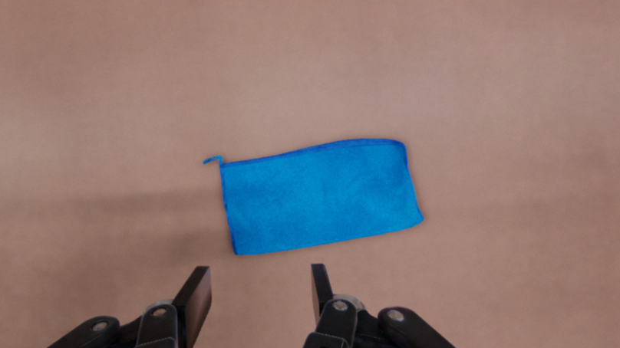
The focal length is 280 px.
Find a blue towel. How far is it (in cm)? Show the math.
Position in the image: (285, 184)
Opposite edges: (224, 207), (411, 180)
Size in pixels = √((411 − 224)² + (207 − 180)²) = 189 px
True size ≈ 29.2 cm
Distance = focal length × true size / size in pixels = 280 × 29.2 / 189 = 43.3 cm
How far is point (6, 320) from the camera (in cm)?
45.4
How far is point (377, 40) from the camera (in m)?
0.433
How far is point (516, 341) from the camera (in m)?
0.444
